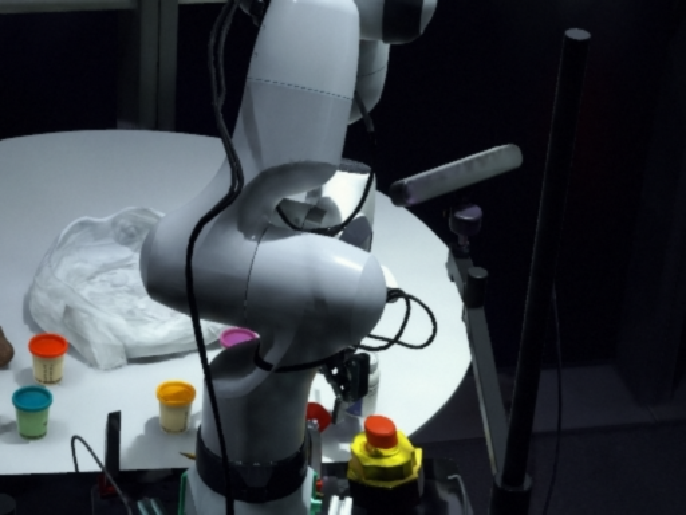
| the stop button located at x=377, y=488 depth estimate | 2.30m |
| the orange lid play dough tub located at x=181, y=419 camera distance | 2.57m |
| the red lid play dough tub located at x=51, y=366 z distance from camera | 2.64m |
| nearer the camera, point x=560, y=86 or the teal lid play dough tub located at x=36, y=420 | point x=560, y=86 |
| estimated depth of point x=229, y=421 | 2.07m |
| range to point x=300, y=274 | 1.98m |
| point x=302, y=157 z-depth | 1.98m |
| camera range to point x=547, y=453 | 3.86m |
